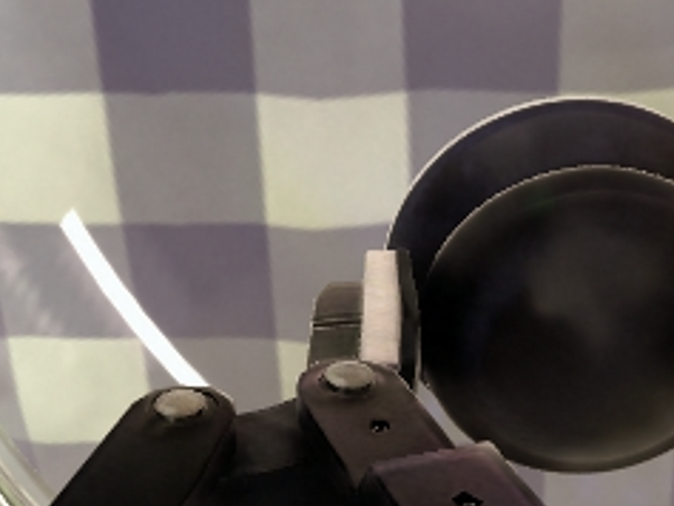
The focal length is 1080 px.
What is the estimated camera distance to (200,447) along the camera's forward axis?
0.108m

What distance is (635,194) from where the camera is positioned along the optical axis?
0.145 metres

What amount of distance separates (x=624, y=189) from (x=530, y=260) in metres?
0.016

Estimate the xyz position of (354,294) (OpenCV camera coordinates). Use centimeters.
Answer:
(0.2, 0.6, 15.3)

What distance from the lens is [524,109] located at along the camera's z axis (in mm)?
161

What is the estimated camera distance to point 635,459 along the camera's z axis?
162 millimetres

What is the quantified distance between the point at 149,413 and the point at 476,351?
0.054 meters

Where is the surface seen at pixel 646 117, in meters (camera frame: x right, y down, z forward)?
(0.046, -0.020, 0.159)

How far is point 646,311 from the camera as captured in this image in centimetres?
14.3

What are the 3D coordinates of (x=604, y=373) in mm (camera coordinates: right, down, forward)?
(36, 16, 145)

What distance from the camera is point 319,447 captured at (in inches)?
4.44

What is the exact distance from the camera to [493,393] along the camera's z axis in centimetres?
15.2

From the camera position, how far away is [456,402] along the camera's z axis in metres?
0.159

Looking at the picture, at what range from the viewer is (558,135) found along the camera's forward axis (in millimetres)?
159
